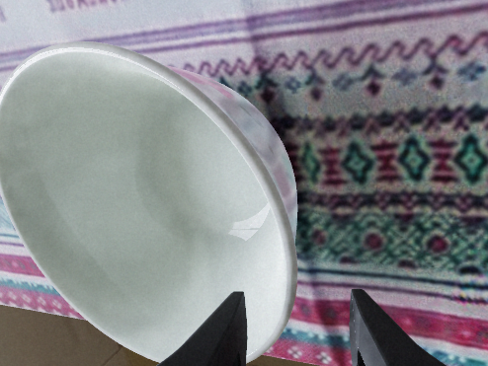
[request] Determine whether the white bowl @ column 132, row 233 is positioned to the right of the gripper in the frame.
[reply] No
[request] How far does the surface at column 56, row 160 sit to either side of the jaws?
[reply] Something like 8.3 cm to the left.
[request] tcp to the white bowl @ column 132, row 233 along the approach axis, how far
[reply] The white bowl @ column 132, row 233: 6.3 cm.
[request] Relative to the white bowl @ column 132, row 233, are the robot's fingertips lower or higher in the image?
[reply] In the image, the robot's fingertips appear lower than the white bowl @ column 132, row 233.
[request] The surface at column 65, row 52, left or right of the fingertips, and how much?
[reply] Around 5.8 cm to the left.
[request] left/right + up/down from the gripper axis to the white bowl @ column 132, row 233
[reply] It's 6.5 cm to the left and 1.8 cm down in the gripper's frame.
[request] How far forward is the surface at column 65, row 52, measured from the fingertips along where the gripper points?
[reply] 2.7 cm from the fingertips.
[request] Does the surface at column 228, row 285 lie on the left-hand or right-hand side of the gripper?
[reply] The surface at column 228, row 285? left.
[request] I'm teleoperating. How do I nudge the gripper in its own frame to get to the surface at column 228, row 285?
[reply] The hand-frame displacement from the fingertips to the surface at column 228, row 285 is 2.5 cm to the left, 2.8 cm down and 4.4 cm forward.
